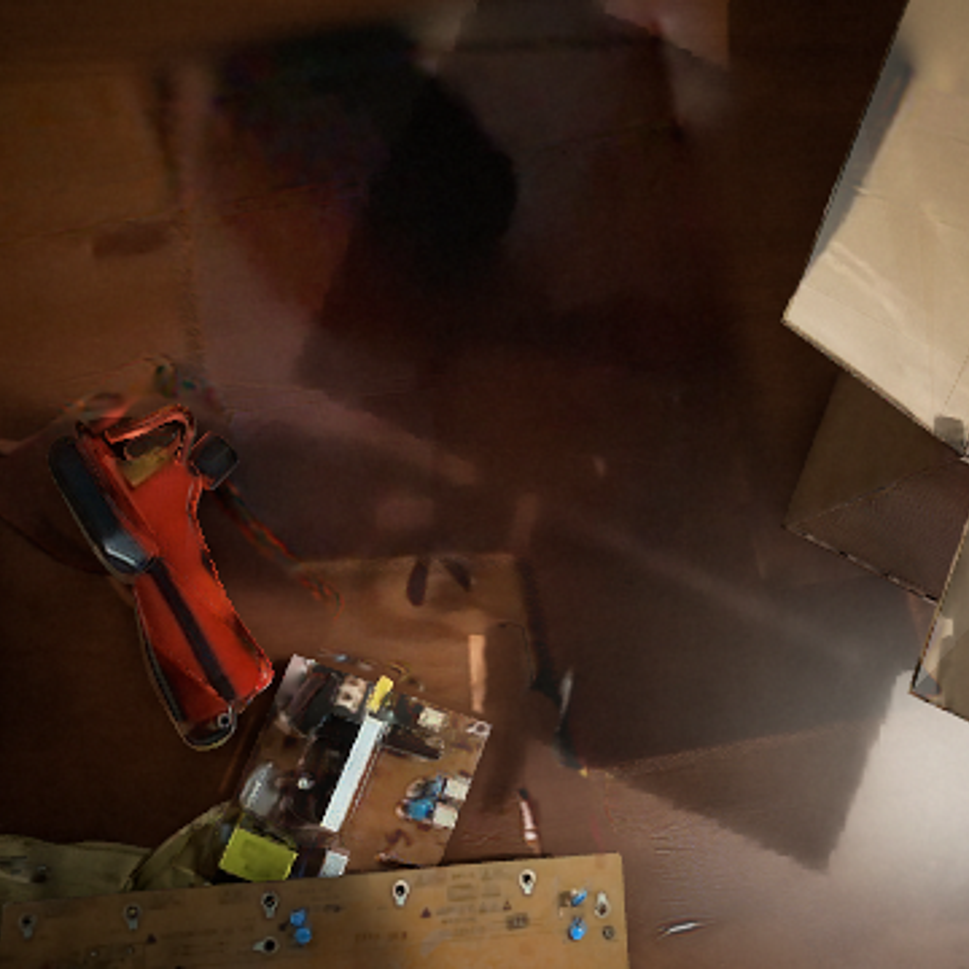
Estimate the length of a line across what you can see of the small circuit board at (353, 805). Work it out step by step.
Actual size: about 10.8 cm
Edges: (248, 760), (446, 845)
Size in the image = sqrt((446 - 248)^2 + (845 - 760)^2) = 215 px
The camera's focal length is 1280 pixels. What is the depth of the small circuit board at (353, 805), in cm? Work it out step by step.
Depth = focal length * actual size / size in the image = 1280 * 10.8 / 215 = 64.3 cm
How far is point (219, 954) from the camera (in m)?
0.588
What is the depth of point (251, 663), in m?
0.617
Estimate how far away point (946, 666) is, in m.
0.527
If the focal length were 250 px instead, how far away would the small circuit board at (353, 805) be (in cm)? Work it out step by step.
Depth = focal length * actual size / size in the image = 250 * 10.8 / 215 = 12.6 cm
